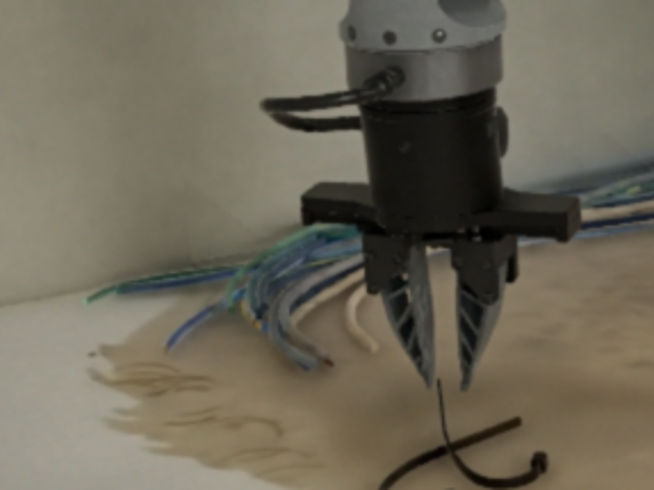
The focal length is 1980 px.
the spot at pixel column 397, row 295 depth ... 40.4 inches.
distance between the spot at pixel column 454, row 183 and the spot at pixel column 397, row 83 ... 2.5 inches.
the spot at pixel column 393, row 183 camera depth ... 38.1 inches.
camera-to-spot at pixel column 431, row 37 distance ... 36.5 inches.
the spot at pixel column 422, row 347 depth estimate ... 40.2 inches.
